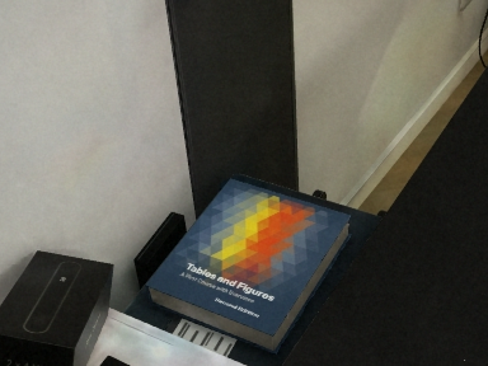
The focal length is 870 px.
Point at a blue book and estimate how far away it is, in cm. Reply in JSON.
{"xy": [230, 266], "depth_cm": 121.3}
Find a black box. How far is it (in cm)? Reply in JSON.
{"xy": [61, 329], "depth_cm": 95.0}
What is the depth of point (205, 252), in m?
1.24
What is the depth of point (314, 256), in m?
1.20
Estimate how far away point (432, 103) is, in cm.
219.9
